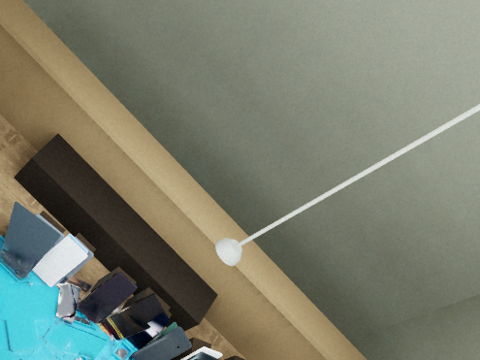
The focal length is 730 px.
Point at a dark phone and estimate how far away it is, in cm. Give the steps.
Pixel: (99, 302)
Edge pixels: (86, 316), (127, 278)
Apparent size = sqrt((127 - 86)**2 + (316 - 278)**2) = 56 px
Physical size ~ 15.2 cm
Depth = focal length * physical size / apparent size = 730 * 15.2 / 56 = 198.1 cm
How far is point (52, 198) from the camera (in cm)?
195.4
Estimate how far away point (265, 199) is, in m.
2.932
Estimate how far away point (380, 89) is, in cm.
239.7
